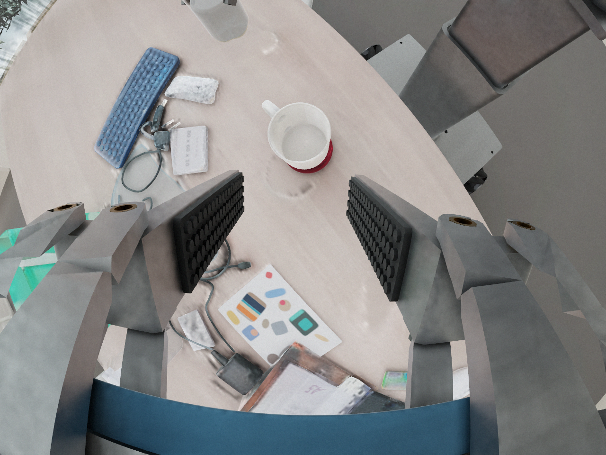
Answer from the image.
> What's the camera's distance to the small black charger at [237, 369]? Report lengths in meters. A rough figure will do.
Approximately 0.50 meters.
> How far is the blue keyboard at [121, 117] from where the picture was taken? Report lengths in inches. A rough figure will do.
19 inches.
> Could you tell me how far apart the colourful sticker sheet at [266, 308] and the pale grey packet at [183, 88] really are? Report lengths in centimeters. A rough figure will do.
It comes to 46 centimeters.
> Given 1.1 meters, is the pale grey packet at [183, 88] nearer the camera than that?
yes
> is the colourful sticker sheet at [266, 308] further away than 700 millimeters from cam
no
